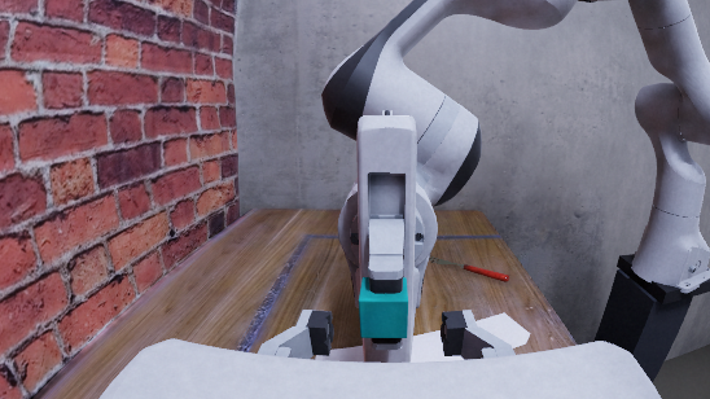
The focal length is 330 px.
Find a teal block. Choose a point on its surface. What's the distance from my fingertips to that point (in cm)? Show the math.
Where the fingertips would meet: pixel (387, 321), depth ≈ 16.2 cm
Teal block: pixel (376, 316), depth ≈ 16.1 cm
Ahead = object depth - fingertip depth = 16.1 - 16.2 = -0.1 cm
Right of the fingertips ≈ -0.5 cm
Down from the fingertips ≈ -0.3 cm
Total distance = √(ahead² + right² + down²) = √((-0.1)² + (-0.5)² + (-0.3)²) = 0.6 cm
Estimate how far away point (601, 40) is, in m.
0.872
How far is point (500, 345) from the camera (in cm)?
12.5
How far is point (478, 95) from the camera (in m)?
0.937
